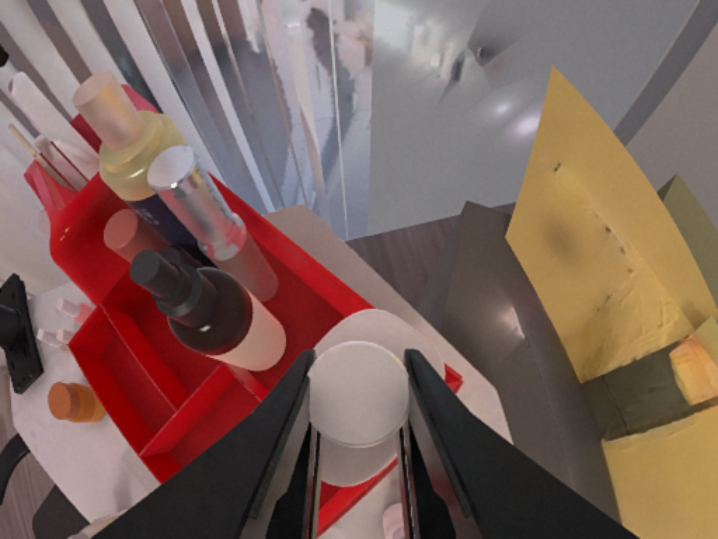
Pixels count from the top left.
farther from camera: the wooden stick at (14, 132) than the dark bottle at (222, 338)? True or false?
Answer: True
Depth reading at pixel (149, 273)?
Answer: About 107 millimetres
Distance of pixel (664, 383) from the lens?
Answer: About 390 millimetres
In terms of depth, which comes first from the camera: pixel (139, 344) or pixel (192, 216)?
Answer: Pixel (192, 216)
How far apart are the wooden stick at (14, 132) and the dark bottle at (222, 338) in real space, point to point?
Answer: About 257 millimetres
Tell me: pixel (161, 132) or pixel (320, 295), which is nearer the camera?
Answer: Pixel (161, 132)
